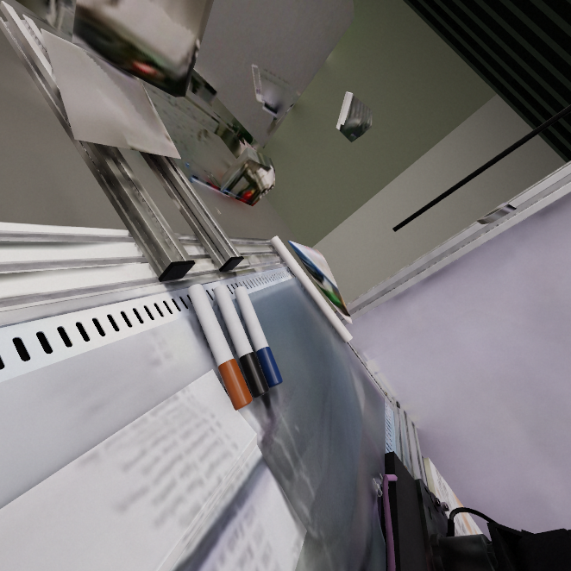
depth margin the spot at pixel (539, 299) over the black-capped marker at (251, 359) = 19.8 centimetres
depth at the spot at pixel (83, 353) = 15.5 centimetres
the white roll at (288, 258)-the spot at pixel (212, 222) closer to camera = the spot at pixel (212, 222)
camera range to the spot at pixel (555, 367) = 45.6 centimetres
